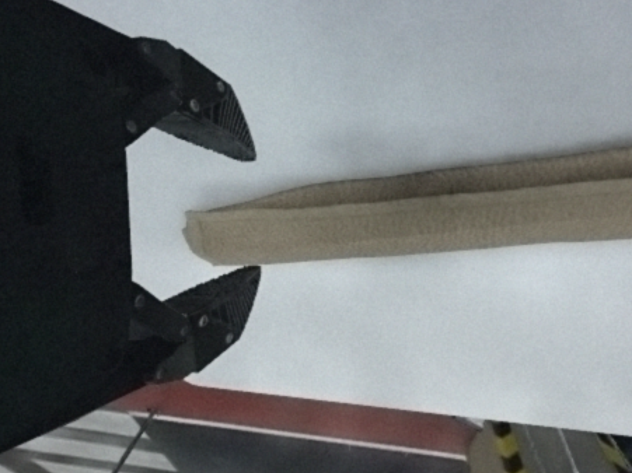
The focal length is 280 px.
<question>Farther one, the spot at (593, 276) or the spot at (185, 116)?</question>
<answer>the spot at (593, 276)</answer>
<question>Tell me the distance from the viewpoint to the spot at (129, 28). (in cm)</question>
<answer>approx. 24.6cm</answer>
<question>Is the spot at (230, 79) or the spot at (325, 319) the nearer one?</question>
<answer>the spot at (230, 79)</answer>
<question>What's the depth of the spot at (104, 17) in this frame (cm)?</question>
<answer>approx. 24.6cm</answer>
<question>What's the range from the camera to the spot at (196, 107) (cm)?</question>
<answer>approx. 12.3cm</answer>
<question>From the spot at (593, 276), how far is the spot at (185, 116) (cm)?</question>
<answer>approx. 40.9cm</answer>
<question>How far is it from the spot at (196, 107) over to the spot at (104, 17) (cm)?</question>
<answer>approx. 21.3cm</answer>
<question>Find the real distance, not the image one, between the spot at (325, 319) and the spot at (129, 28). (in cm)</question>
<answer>approx. 37.3cm</answer>
